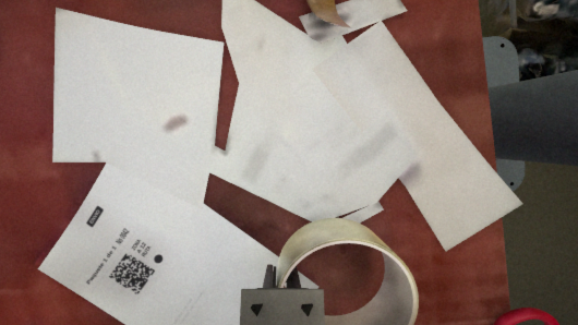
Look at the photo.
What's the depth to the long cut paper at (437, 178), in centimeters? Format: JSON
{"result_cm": 23.6}

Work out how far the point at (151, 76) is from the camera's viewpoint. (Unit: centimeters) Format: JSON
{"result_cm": 22.1}

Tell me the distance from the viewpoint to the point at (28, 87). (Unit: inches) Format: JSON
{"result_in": 8.7}

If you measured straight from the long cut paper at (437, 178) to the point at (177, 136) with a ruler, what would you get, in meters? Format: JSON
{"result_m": 0.222}

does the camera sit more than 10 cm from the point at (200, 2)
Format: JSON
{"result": true}

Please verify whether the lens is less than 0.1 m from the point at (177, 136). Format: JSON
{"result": false}

